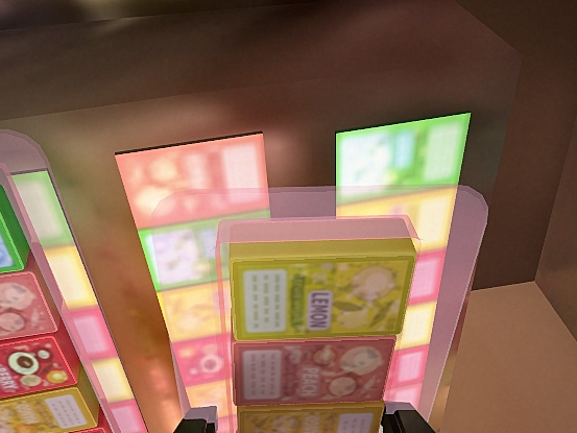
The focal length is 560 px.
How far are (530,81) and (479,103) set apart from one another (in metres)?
0.094

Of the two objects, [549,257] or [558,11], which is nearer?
[558,11]

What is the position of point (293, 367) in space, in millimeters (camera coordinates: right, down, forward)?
(1, 23, 86)

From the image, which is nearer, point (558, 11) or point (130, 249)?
point (130, 249)

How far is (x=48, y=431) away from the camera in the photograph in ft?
0.408

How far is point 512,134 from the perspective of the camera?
19.4 cm

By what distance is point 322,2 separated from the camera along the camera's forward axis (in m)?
0.121

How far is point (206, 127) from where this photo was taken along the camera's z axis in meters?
0.095

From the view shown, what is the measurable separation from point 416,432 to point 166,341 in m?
0.061

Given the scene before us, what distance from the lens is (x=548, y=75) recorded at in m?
0.182

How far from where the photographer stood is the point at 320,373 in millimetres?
88

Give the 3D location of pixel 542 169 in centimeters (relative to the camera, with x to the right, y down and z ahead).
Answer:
(9.3, -1.7, 20.7)

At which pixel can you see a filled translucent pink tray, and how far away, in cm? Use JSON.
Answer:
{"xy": [281, 272], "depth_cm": 7.4}

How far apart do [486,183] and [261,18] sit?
0.187 ft

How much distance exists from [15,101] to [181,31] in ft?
0.114

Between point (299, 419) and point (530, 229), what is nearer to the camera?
point (299, 419)

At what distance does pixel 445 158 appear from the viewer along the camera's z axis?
0.353 feet

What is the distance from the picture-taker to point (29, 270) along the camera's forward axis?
0.095 m
